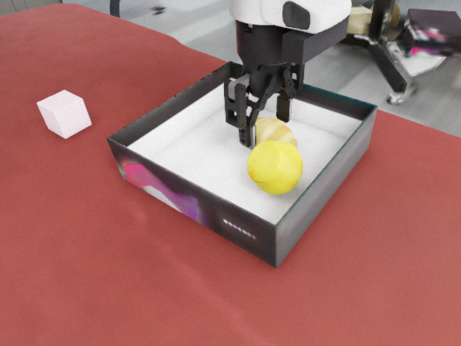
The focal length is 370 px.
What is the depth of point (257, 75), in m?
0.430
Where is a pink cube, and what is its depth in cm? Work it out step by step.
Position in the image: (61, 112)
Endpoints: (56, 94), (74, 134)
Size in pixels = sqrt((74 - 56)^2 + (134 - 94)^2) = 44 px
Physical size ≈ 6.9 cm
Distance = focal length * physical size / size in pixels = 370 * 6.9 / 44 = 58.0 cm
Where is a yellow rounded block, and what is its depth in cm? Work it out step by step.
Position in the image: (266, 160)
Endpoints: (256, 146), (296, 186)
Size in pixels = sqrt((296 - 256)^2 + (186 - 146)^2) = 57 px
Physical size ≈ 6.9 cm
Distance = focal length * physical size / size in pixels = 370 * 6.9 / 57 = 44.8 cm
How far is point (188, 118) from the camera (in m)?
0.567
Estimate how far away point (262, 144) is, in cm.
44.6
